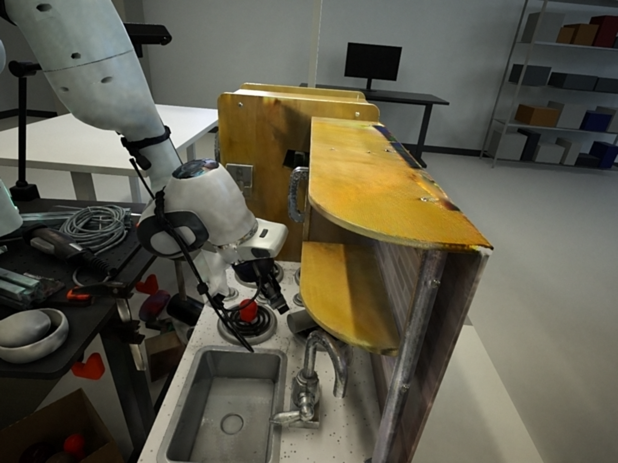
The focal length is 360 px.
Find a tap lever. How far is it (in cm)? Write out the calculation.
Location: (289, 417)
Edges: (277, 425), (314, 403)
Size in the image = √((314 - 277)² + (425 - 403)²) = 43 px
Real size ≈ 6.7 cm
Distance = focal length · real size / size in the image = 360 · 6.7 / 43 = 56.1 cm
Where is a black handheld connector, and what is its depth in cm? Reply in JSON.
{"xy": [62, 250], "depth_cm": 70.3}
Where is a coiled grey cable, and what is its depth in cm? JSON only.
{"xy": [83, 212], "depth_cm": 82.3}
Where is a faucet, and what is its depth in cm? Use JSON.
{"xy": [338, 368], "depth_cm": 50.8}
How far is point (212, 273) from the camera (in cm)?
61.3
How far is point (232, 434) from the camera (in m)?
0.654
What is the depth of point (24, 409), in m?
1.181
